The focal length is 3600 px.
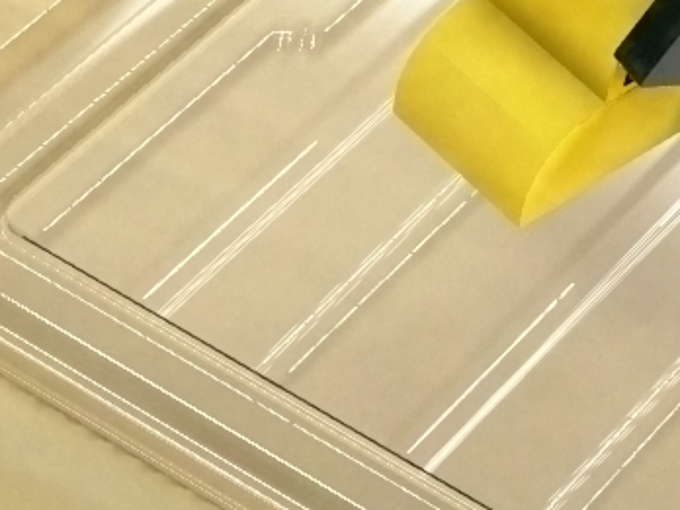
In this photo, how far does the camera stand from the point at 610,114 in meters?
0.572

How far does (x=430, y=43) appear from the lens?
582mm

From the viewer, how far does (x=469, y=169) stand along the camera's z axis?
22.83 inches

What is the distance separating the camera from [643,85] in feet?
1.838

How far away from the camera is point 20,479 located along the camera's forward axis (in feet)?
1.866
